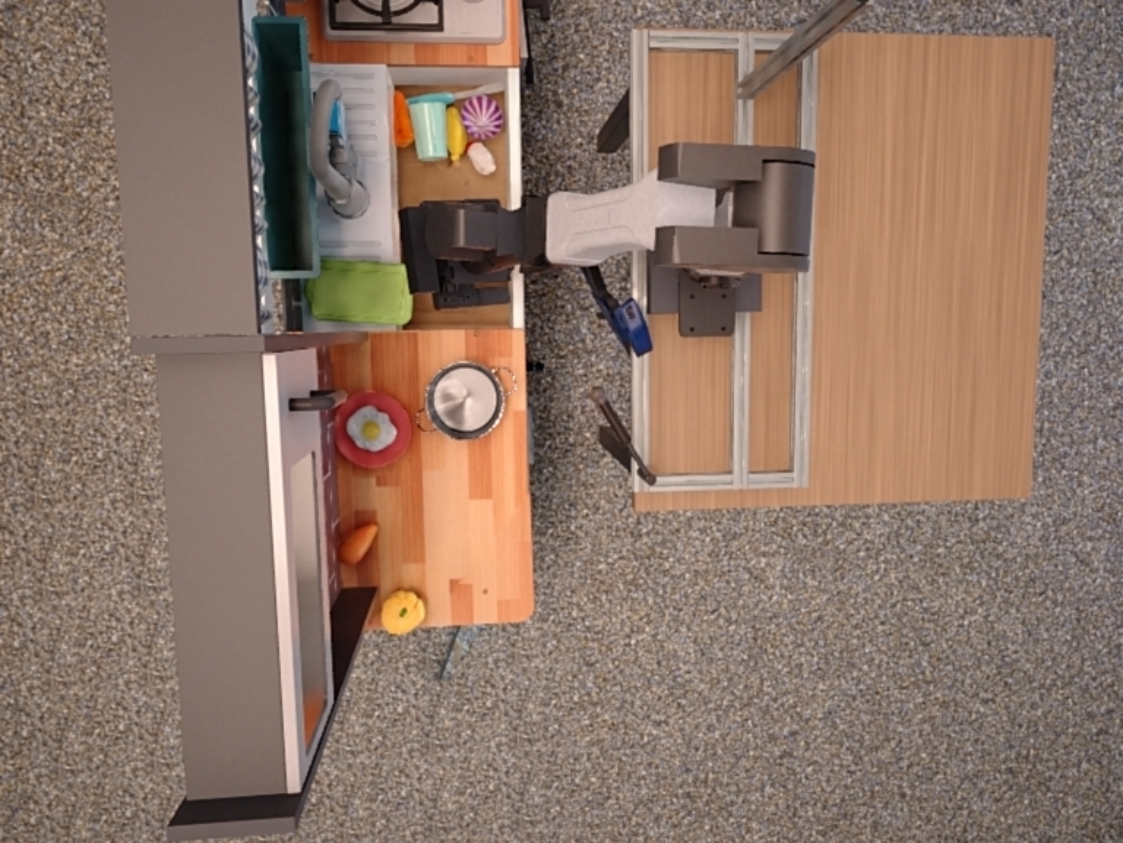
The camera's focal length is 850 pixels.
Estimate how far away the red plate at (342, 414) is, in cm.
104.9
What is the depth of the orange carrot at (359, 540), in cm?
103.3
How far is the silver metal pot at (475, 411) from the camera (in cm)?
103.9
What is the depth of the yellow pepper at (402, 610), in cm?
105.2
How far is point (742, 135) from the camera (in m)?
1.062
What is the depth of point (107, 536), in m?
1.571
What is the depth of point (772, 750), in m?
1.754
